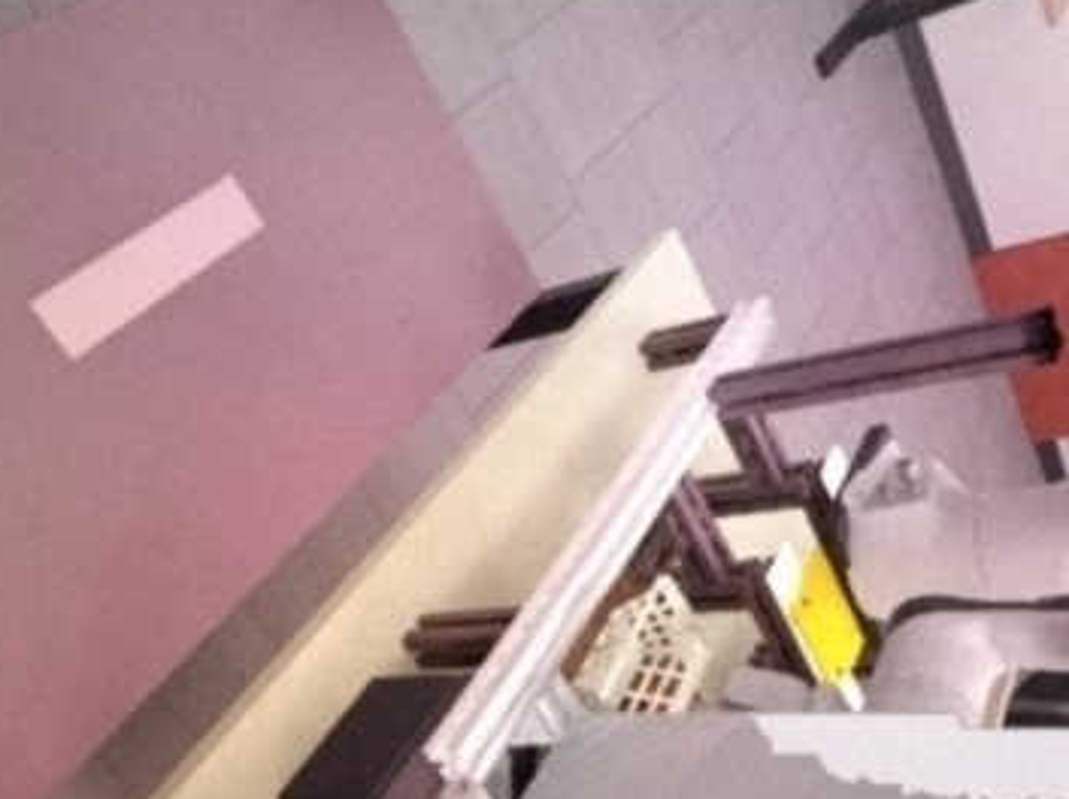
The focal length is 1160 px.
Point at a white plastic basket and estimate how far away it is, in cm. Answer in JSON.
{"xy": [589, 682], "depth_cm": 105.7}
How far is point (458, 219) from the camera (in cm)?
117.0
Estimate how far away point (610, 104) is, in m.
2.690
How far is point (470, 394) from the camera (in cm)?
221.6
